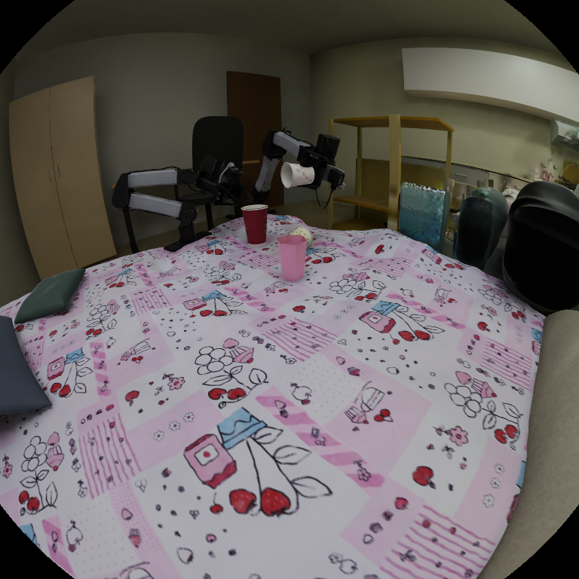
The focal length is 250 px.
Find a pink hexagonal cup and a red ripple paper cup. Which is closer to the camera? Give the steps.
Pink hexagonal cup: at (292, 254), depth ≈ 54.9 cm
Red ripple paper cup: at (258, 232), depth ≈ 78.7 cm
Comparison: 54.9 < 78.7
Answer: pink hexagonal cup
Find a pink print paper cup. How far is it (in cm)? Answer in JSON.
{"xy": [300, 178], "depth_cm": 60.3}
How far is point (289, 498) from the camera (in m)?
0.17
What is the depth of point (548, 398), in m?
0.18
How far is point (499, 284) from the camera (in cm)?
49.4
